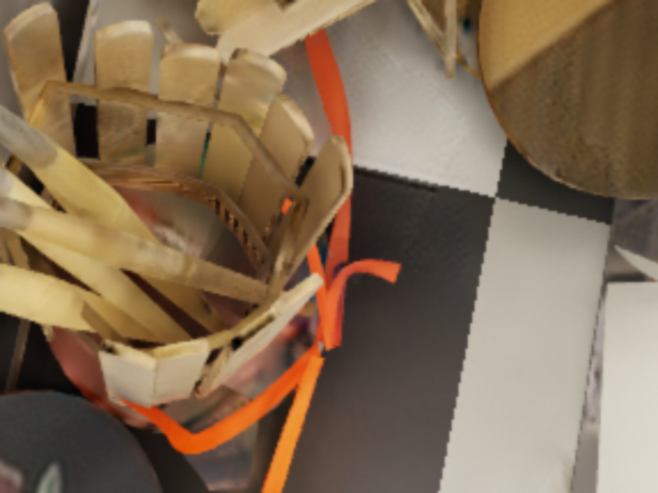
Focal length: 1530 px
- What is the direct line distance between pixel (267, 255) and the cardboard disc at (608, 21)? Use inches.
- 3.9 inches
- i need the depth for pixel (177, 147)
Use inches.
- 12.8 inches
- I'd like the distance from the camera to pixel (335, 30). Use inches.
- 14.9 inches
